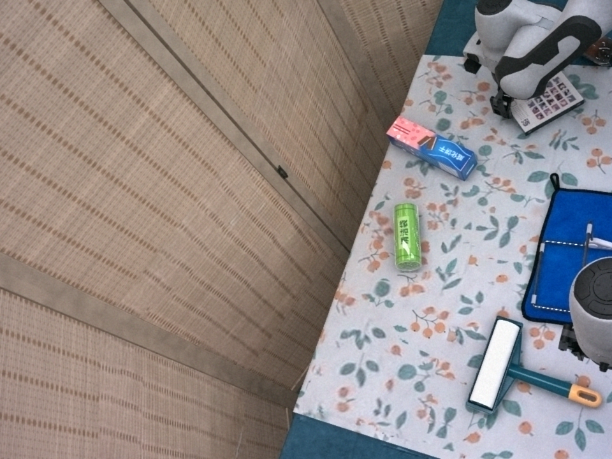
Input: How far into the scene is the green cylindrical pack at 401,220, counting from the camera? Round it.
Output: Roughly 1.5 metres
Input: Where along the depth axis is the wire rack at 602,245, counting from the camera? Round it.
Output: Roughly 1.3 metres
Input: Checking: how far is the spot at 607,50 from my camera right now? Round it.
Output: Roughly 1.5 metres
Input: Could you estimate how far the lint roller at 507,348 is from the camera? Round it.
Output: Roughly 1.3 metres
